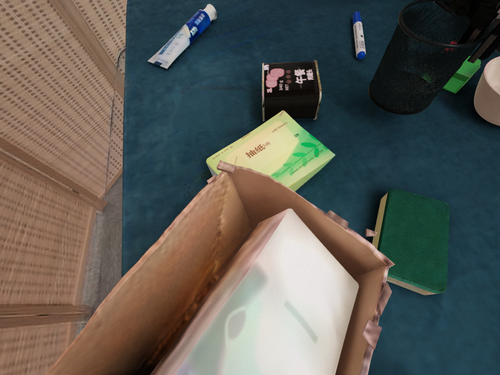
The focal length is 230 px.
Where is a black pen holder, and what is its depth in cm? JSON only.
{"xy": [442, 65], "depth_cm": 24.4}
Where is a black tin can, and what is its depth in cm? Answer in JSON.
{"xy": [298, 91], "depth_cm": 33.3}
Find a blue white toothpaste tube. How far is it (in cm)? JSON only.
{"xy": [203, 22], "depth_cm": 49.9}
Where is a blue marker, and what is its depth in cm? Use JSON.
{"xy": [360, 55], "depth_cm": 42.5}
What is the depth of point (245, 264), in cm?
13.3
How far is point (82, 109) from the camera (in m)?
0.927
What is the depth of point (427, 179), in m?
0.313
